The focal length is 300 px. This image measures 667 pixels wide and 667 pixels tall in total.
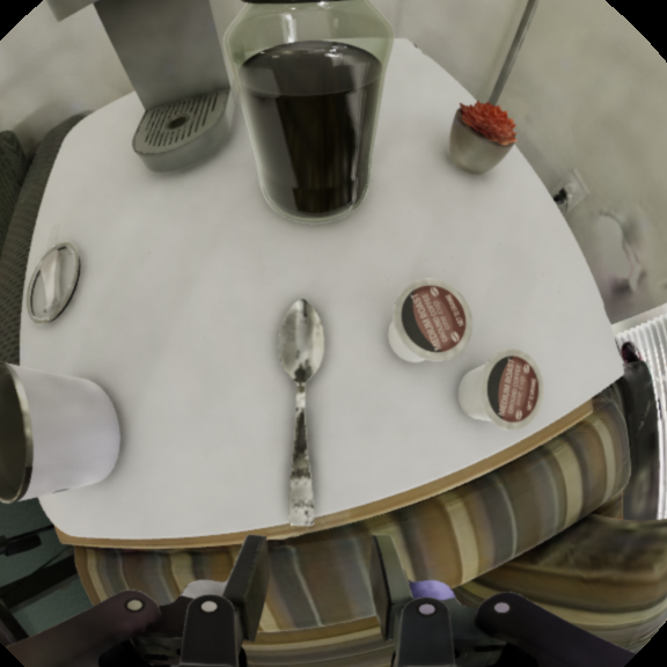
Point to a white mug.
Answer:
(42, 412)

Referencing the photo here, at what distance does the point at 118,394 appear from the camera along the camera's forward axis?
0.20m

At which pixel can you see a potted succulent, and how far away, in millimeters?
(479, 152), 217 millimeters

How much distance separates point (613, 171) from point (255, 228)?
0.71 m

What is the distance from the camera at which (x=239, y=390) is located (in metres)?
0.20

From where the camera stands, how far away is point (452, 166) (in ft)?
0.84

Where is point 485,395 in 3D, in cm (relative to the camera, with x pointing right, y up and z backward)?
(8.8, -3.5, -15.8)

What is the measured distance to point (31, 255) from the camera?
0.23 meters

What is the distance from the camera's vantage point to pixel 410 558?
8.34 inches

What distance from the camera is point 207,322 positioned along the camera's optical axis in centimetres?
21.2

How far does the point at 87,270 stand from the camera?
0.729ft

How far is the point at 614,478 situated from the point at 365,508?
31.4 centimetres

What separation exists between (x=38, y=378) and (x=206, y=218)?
0.601ft

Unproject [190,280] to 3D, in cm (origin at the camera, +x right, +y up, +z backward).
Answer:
(-11.2, 4.2, -22.0)

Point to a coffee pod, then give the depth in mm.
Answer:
(445, 316), 168 mm

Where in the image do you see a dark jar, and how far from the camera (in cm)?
(323, 146), 15.3 cm

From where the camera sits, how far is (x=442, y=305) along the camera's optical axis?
0.17 m

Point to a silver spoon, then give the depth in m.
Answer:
(305,328), 0.210 m

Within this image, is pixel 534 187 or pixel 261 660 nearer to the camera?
pixel 534 187

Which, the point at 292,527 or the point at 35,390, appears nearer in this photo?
the point at 35,390

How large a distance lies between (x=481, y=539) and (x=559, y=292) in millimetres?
239

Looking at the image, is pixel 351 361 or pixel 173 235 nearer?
pixel 351 361
